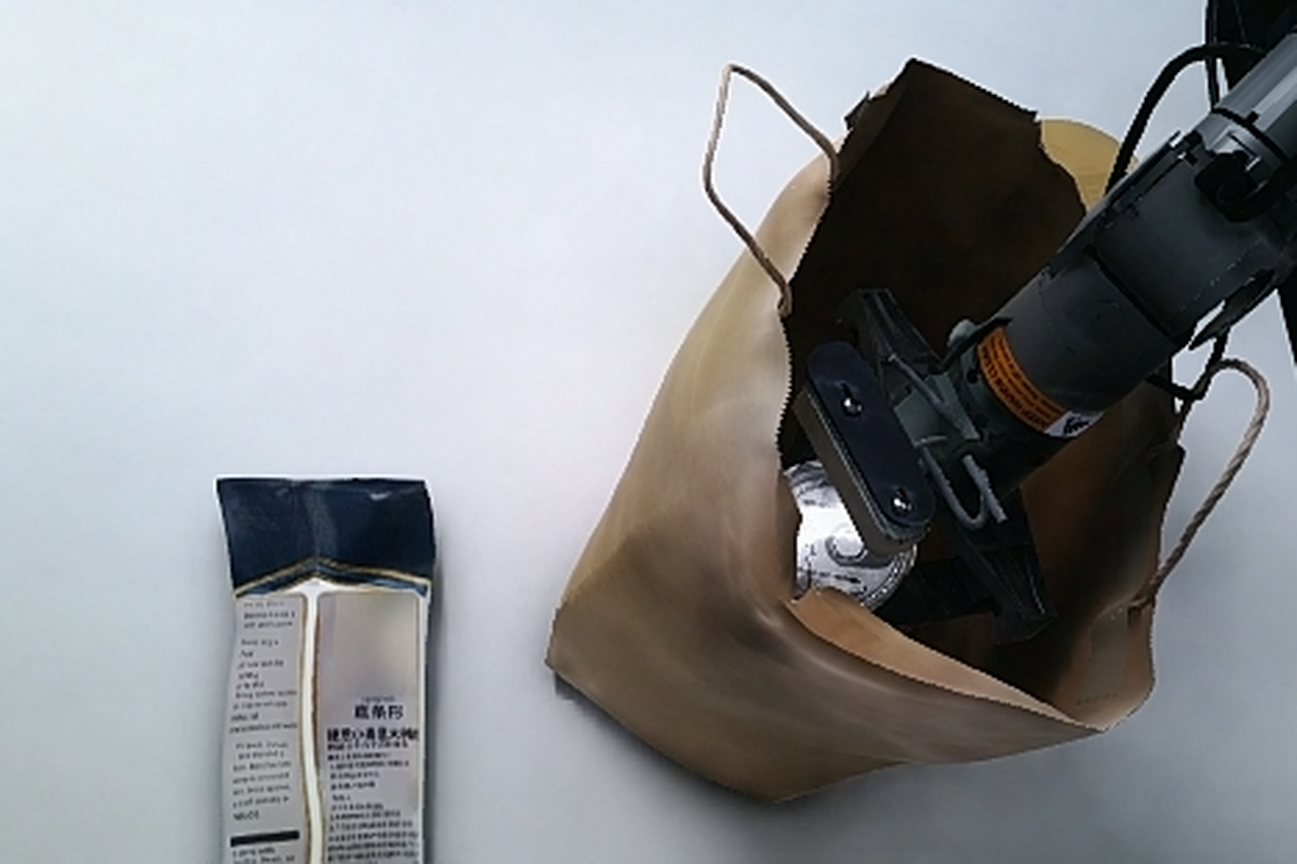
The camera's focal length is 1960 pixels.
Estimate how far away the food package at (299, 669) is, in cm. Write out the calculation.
Actual span ≈ 8.6 cm
Edges: (231, 669), (424, 669)
Span in pixels = 424 − 231 = 193 px
Depth = focal length × actual span ÷ span in pixels = 1960 × 8.6 ÷ 193 = 87.3 cm
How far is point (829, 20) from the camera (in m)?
1.12
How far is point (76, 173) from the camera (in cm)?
98.2
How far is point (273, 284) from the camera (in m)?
0.98
